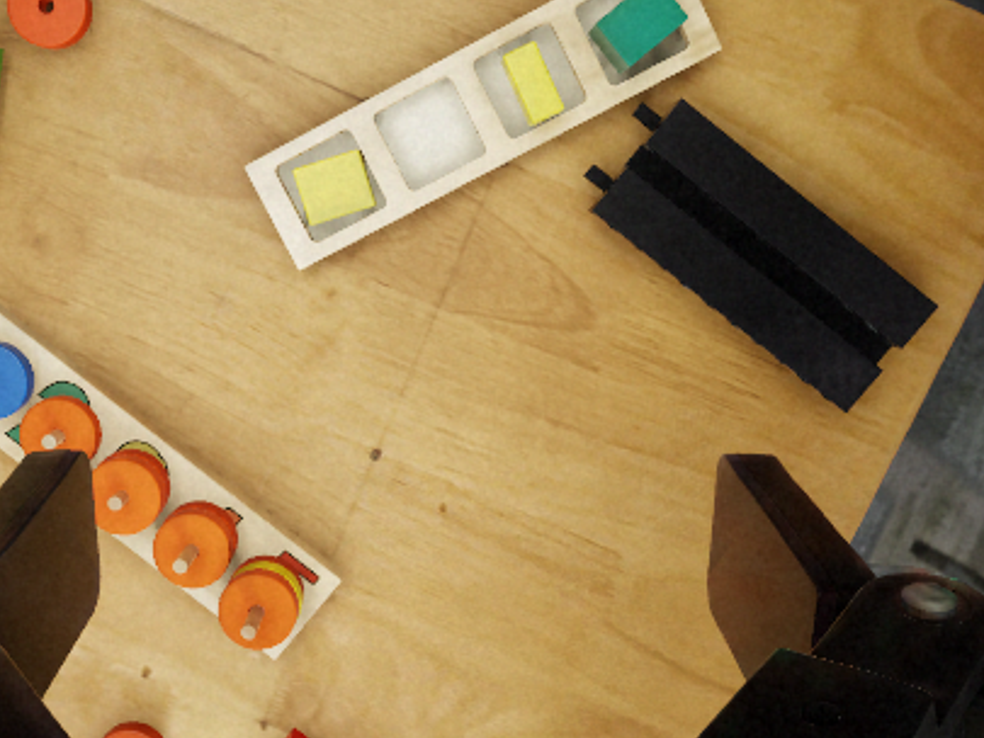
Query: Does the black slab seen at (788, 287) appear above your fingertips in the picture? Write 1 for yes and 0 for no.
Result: 1.
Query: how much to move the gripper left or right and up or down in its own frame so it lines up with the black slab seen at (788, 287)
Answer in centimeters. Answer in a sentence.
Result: The gripper should go 17.4cm to the right and 5.8cm down.
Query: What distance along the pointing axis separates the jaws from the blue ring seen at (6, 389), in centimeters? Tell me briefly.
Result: Roughly 35.4cm.
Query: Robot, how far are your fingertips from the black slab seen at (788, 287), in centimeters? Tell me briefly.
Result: 41.0cm in a straight line.
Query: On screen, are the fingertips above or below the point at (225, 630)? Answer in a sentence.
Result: The fingertips appear above the point at (225, 630) in the photo.
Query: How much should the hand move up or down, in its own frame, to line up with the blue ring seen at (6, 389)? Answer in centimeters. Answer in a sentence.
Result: For the arm to point straight at the blue ring seen at (6, 389), its up/down shift in the gripper frame is 10.4cm down.
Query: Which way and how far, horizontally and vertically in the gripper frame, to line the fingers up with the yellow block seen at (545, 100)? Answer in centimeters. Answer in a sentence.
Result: The alignment correction needed for the yellow block seen at (545, 100) in the tool frame is 5.8cm to the right and 2.7cm up.
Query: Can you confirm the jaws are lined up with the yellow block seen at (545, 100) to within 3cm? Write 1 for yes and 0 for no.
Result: 0
